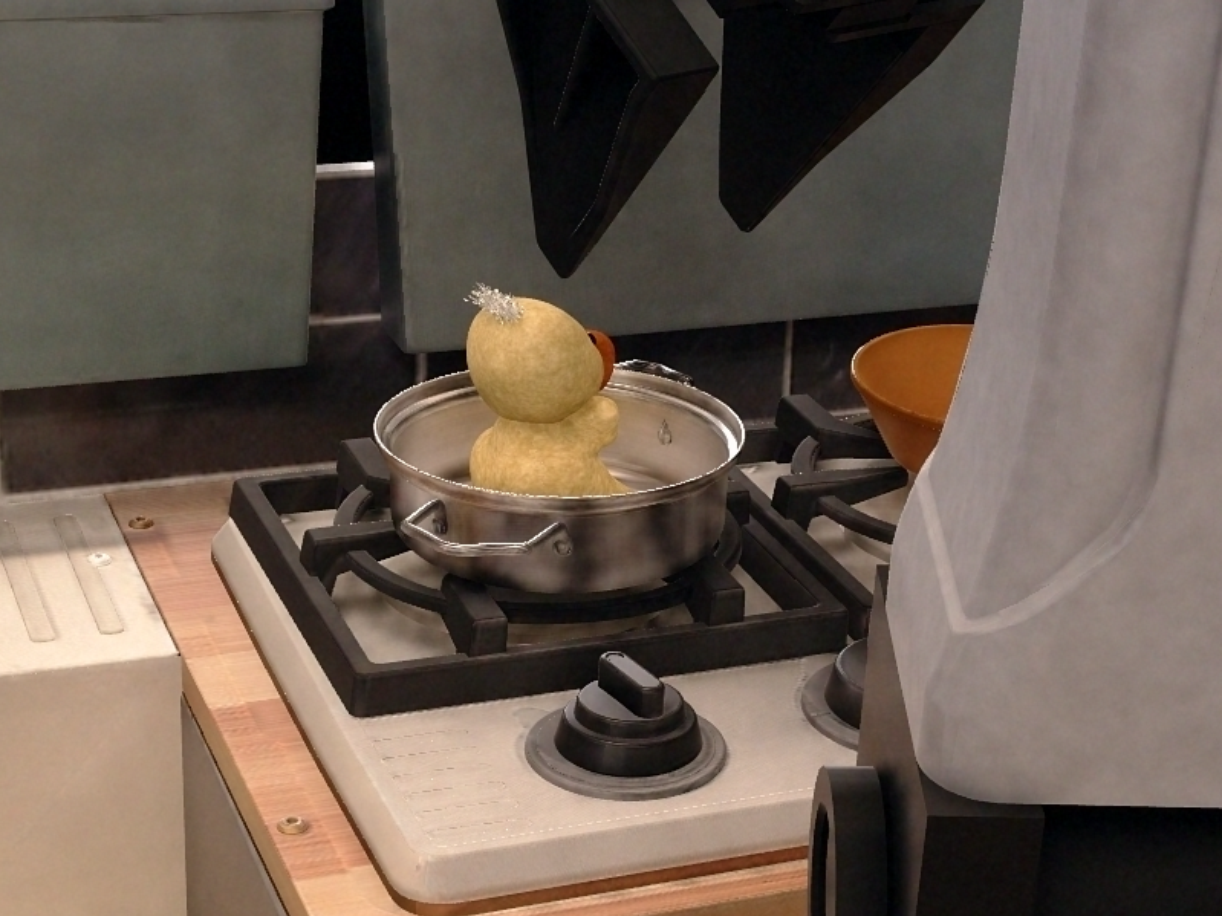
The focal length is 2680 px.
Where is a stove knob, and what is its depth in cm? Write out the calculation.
Location: (637, 707)
Edge pixels: (578, 694), (683, 767)
Span in the image = √((683 − 578)² + (767 − 694)²) = 128 px
True span ≈ 3.1 cm
Distance = focal length × true span ÷ span in the image = 2680 × 3.1 ÷ 128 = 64.9 cm
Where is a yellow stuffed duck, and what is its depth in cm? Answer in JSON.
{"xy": [551, 393], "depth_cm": 68.5}
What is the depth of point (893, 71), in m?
0.646
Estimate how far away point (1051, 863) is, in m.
0.351
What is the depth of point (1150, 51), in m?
0.293
